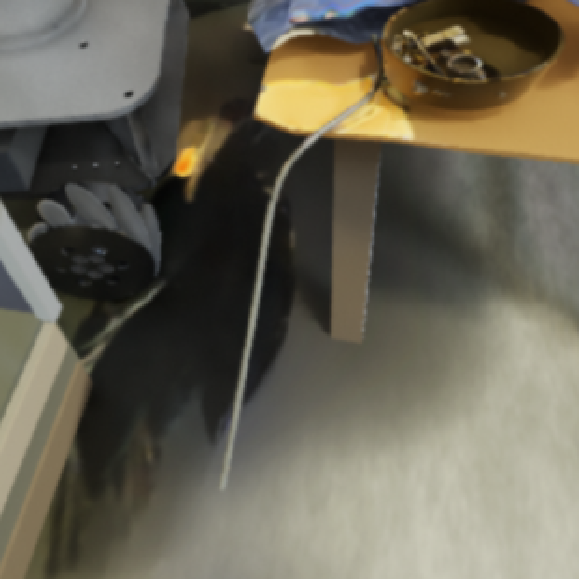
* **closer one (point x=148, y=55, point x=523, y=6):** point x=523, y=6
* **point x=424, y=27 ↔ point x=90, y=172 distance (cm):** 53.7
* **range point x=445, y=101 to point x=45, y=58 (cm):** 58.5
